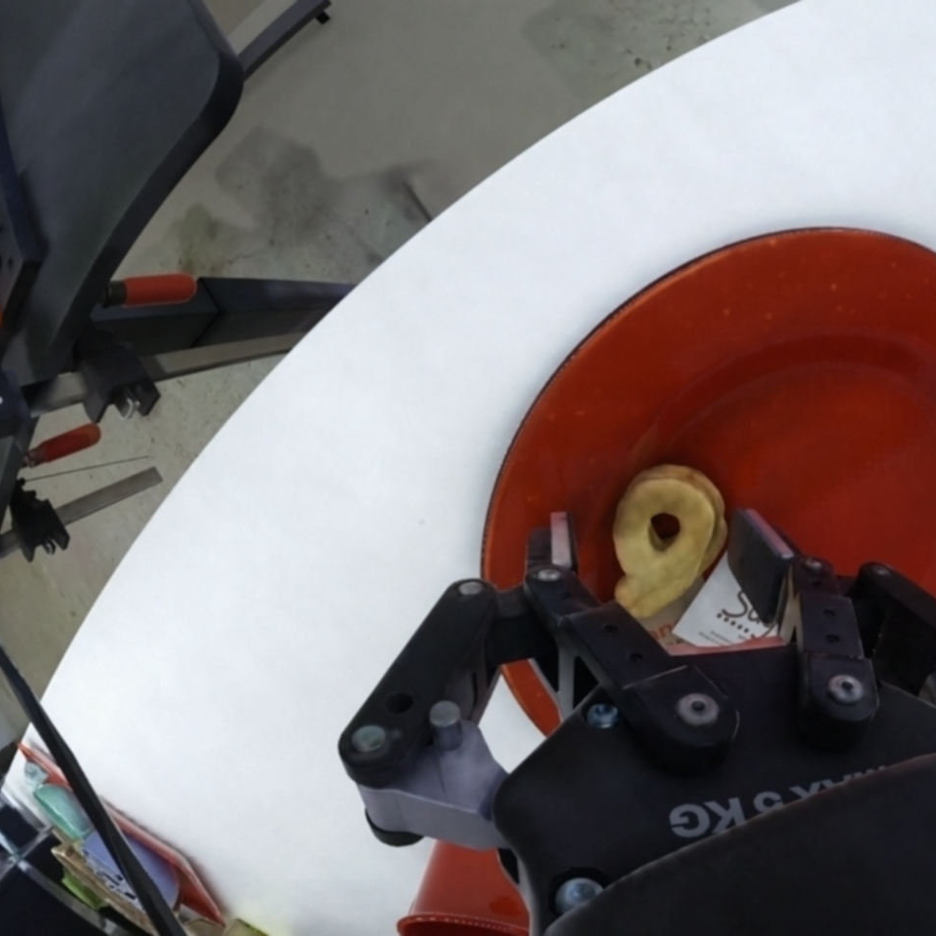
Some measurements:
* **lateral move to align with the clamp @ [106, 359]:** Left: 28.6 cm
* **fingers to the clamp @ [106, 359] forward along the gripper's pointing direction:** 7.4 cm
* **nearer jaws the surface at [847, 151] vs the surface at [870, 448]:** The surface at [870, 448]
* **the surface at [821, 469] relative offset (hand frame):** Right: 6.8 cm, up: 2.0 cm, forward: 0.9 cm
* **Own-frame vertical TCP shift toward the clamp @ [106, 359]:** Up
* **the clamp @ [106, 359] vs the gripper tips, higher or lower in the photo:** Higher
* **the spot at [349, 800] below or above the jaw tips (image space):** Below
